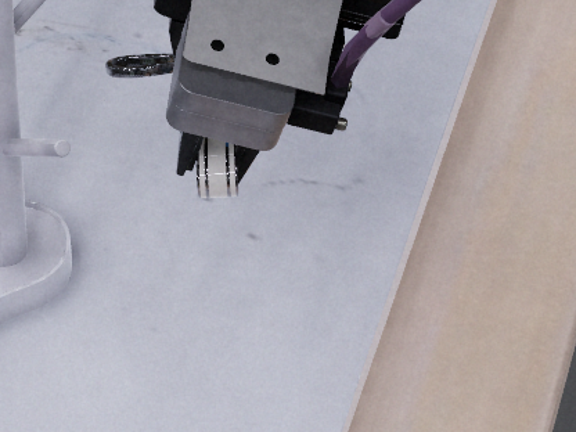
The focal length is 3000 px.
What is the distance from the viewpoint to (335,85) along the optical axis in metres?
1.060

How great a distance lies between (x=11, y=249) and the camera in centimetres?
128.4

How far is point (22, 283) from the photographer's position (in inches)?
50.51

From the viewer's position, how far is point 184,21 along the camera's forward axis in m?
1.099

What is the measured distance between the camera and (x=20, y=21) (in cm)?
121.2

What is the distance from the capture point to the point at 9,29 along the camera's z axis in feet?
3.941

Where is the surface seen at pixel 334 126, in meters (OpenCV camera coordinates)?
(0.016, -0.032, 1.064)

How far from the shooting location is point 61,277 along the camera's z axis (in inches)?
50.85

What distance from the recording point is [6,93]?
1.222m

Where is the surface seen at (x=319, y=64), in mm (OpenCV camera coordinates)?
(11, -54, 1059)

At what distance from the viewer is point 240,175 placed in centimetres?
115.8
